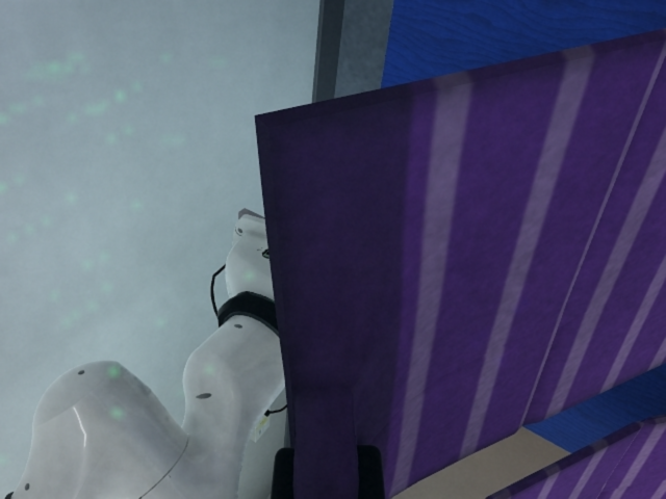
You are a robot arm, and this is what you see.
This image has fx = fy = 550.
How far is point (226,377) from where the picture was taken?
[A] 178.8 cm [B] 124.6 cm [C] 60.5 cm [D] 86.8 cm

C

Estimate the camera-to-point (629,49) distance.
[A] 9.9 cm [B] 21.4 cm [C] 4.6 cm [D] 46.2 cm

A

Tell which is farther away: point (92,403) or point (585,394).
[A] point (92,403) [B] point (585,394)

A

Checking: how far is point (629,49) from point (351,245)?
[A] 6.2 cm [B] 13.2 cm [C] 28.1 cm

A

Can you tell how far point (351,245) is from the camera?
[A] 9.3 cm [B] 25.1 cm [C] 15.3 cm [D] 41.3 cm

A

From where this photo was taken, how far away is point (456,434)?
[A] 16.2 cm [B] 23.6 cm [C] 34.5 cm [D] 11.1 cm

A

